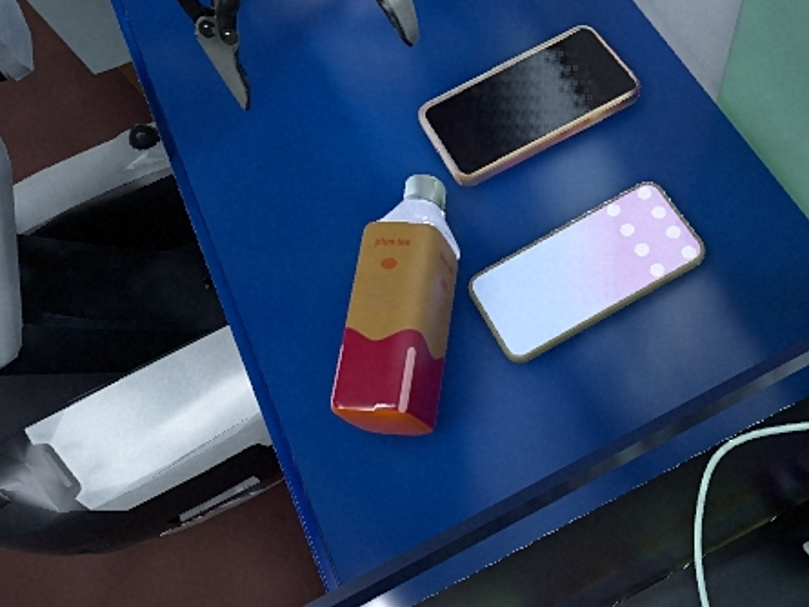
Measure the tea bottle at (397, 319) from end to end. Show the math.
True size ≈ 16.1 cm
Opposite edges: (379, 432), (418, 199)
Size in pixels = √((418 - 379)² + (432 - 199)²) = 236 px
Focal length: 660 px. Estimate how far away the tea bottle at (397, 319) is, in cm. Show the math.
Distance from the camera = focal length · true size / size in pixels = 660 · 16.1 / 236 = 45.0 cm
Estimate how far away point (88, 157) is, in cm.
107.5
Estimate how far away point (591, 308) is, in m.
0.46
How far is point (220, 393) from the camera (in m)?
0.92
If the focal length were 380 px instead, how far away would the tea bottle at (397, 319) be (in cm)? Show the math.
Distance from the camera = focal length · true size / size in pixels = 380 · 16.1 / 236 = 25.9 cm
